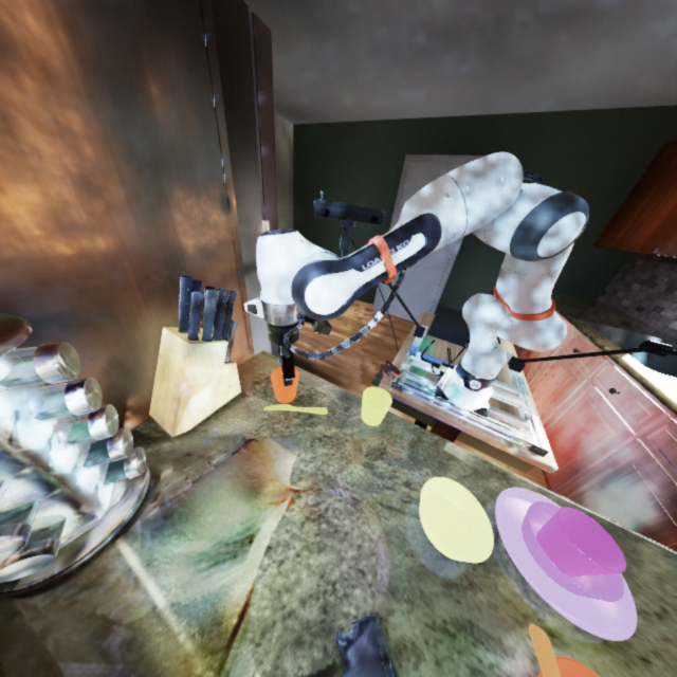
[INFO] greater camera distance (the purple bowl near [614, 593], the purple plate near [515, 500]): The purple plate.
[INFO] greater camera distance (the purple cup near [562, 543], the orange knife near [548, 663]): The purple cup.
[INFO] greater camera distance (the surface at [227, 353], the wooden knife block near [180, 374]): The surface at [227, 353].
